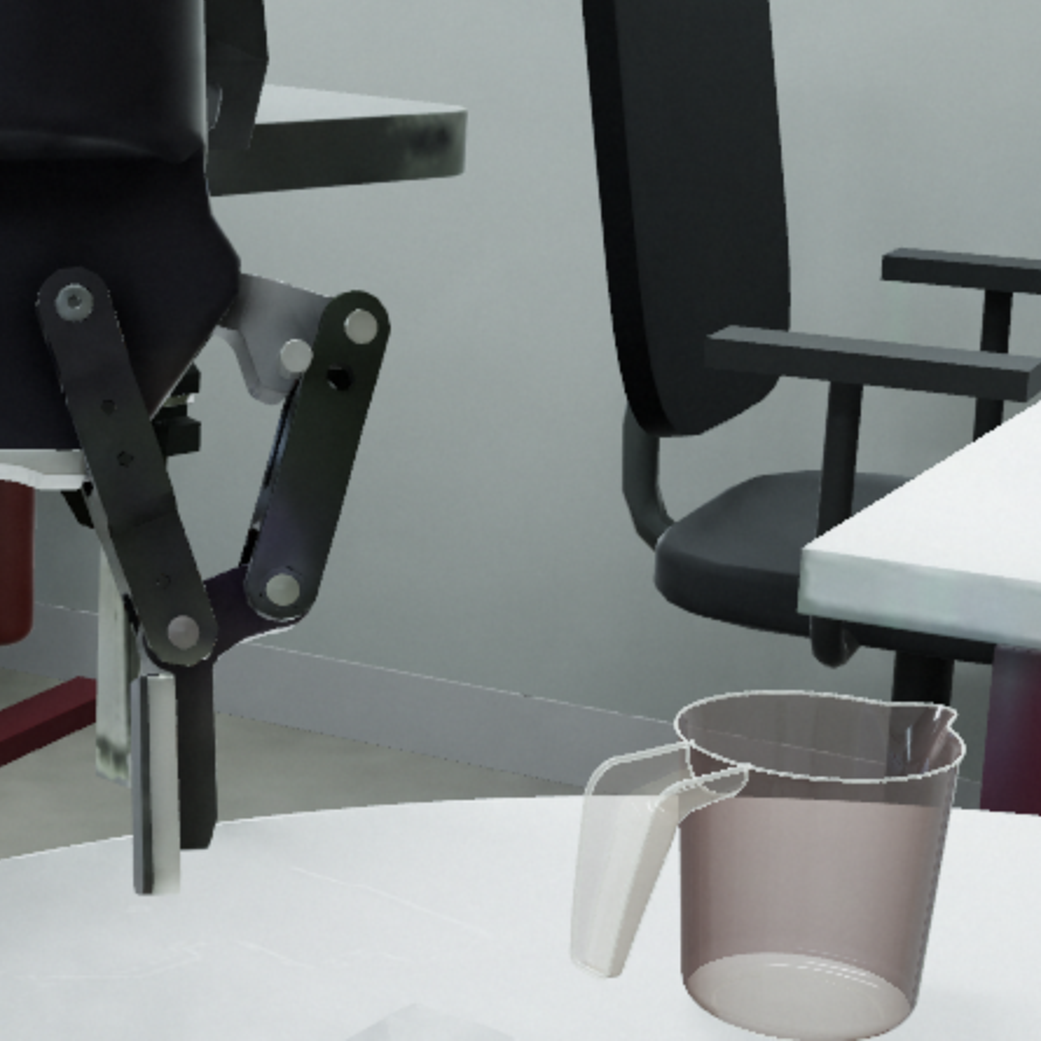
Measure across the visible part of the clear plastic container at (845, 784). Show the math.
Actual span: about 10.3 cm
Edges: (577, 841), (937, 881)
Span in the image = sqrt((937 - 577)^2 + (881 - 841)^2) = 362 px
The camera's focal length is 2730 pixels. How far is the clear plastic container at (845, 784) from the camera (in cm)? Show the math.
Depth = focal length * actual span / span in the image = 2730 * 10.3 / 362 = 77.7 cm
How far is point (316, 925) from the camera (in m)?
0.863
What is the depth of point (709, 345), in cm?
224.6
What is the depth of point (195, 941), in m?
0.848
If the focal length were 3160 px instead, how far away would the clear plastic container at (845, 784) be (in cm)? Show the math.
Depth = focal length * actual span / span in the image = 3160 * 10.3 / 362 = 89.9 cm
